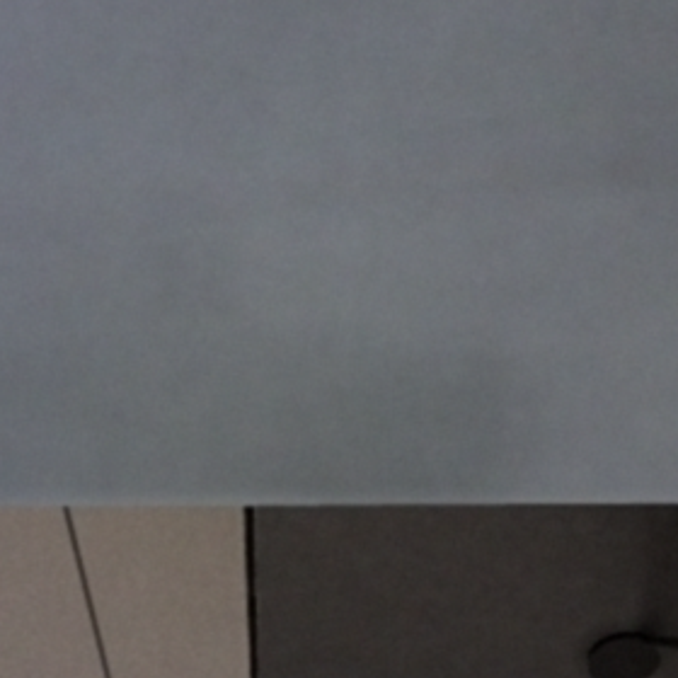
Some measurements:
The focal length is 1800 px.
**Question:** Tell me the distance from the viewpoint to the spot at x=480, y=674. (in cm)
**Answer:** 69.3

**Question:** So how far is the spot at x=129, y=548 from the spot at x=480, y=674 (cm)?
**Answer:** 55.4

**Question:** is the spot at x=173, y=524 behind the spot at x=558, y=509 depth-wise
**Answer:** yes

**Question:** Give me the range from the camera to the spot at x=463, y=601. (in cm)
**Answer:** 66.7

**Question:** What's the z-distance of the spot at x=269, y=531 from the camera (cm)?
**Answer:** 63.7

**Question:** For this image, is the spot at x=129, y=548 less than 250 centimeters away from the camera?
**Answer:** yes

**Question:** what is distance of the spot at x=141, y=516 to the camera
(in cm)
**Answer:** 119.3

